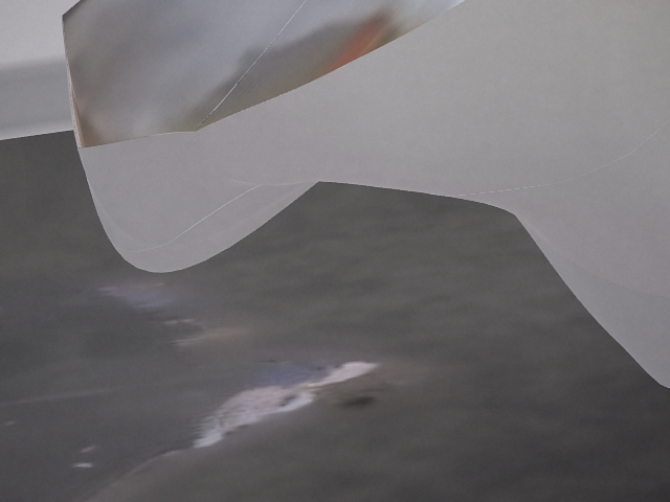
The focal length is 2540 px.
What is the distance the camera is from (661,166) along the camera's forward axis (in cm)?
109.0

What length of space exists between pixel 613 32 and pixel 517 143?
7.3 cm

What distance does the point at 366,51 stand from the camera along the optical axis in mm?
1379

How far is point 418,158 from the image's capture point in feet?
3.698

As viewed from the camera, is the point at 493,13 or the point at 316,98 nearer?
the point at 493,13

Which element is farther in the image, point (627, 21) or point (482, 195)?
point (482, 195)

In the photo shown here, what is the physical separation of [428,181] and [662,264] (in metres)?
0.110

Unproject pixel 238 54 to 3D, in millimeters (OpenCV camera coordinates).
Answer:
(-54, -109, 1418)

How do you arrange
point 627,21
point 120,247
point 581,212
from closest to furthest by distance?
point 627,21 → point 581,212 → point 120,247

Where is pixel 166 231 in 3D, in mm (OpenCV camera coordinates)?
(-86, -10, 1307)

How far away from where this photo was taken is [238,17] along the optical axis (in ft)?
4.650

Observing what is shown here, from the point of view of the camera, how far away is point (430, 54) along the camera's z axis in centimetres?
109.4

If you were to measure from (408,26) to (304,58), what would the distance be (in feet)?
0.232

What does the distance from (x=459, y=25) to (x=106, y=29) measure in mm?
373

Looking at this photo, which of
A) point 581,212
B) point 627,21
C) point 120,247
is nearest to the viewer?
point 627,21

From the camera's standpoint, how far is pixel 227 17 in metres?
1.418

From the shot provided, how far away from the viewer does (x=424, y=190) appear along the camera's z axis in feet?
3.772

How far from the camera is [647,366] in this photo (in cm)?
124.6

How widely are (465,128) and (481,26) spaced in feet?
0.167

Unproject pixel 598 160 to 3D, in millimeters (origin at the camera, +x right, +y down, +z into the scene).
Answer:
(113, -39, 1092)

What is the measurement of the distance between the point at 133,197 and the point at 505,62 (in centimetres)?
28.4

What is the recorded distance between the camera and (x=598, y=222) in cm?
112.4

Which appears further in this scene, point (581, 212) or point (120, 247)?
point (120, 247)
